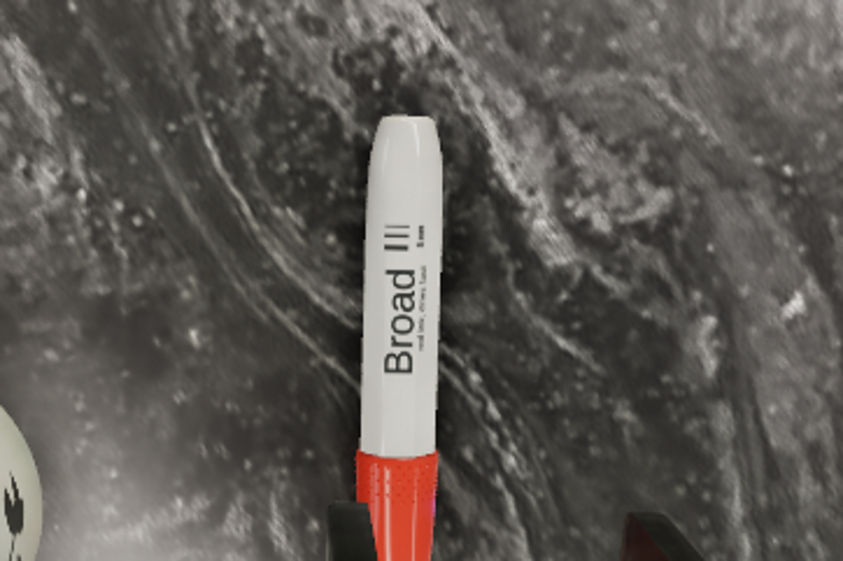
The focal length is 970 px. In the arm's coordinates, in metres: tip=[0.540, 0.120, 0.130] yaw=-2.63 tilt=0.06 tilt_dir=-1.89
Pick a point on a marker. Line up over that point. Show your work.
Marker: at (390, 206)
Where the gripper would land: (419, 414)
Gap right in the image ≈ -0.010 m
Gap up in the image ≈ 0.054 m
Image right, in the arm's axes = (cos(yaw), sin(yaw)) = (cos(-2.63), sin(-2.63)) = (-0.872, -0.490)
Image up, in the arm's axes = (-sin(yaw), cos(yaw)) = (0.490, -0.872)
Move = gap right * image right + gap up * image up = -0.010 * (-0.872, -0.490) + 0.054 * (0.490, -0.872) = (0.035, -0.042) m
Goal = tip + move = (0.540, 0.120) + (0.035, -0.042) = (0.575, 0.078) m
Distance to move = sqrt(0.035^2 + (-0.042)^2) = 0.055 m
Lined up to begin with (within 0.02 m)? 0.055 >= 0.02, so no
